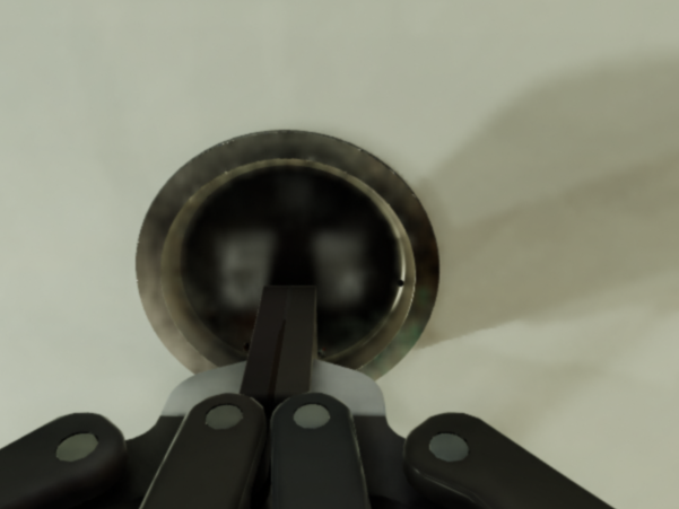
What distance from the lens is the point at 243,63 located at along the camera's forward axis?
10.0cm

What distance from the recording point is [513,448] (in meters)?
0.08

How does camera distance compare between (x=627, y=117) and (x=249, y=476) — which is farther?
(x=627, y=117)

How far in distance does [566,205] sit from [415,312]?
3.7 cm

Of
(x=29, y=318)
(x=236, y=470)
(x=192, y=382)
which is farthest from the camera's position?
(x=29, y=318)

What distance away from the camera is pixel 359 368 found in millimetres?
126

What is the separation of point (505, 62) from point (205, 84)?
54 millimetres

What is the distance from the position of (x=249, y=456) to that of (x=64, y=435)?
0.03 metres

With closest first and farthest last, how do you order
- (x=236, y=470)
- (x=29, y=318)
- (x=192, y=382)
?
(x=236, y=470)
(x=192, y=382)
(x=29, y=318)

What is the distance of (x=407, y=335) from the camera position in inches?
4.85

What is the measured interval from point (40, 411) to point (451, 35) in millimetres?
118

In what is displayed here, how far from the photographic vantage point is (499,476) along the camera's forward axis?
2.83 inches

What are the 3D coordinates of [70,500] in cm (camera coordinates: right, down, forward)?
(-3.4, 3.1, 7.2)

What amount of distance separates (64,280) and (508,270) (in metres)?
0.09

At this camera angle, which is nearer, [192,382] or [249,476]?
[249,476]

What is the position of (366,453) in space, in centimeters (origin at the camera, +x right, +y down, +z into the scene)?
(0.4, 2.9, 8.4)

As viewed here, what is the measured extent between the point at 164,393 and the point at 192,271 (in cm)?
3.0

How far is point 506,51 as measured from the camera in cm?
10.1

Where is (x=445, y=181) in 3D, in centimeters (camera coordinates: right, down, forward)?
(2.0, -1.4, 11.0)

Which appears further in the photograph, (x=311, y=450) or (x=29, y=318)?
(x=29, y=318)

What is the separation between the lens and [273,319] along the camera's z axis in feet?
0.36

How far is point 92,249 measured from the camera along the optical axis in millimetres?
114

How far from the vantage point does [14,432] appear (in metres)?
0.13
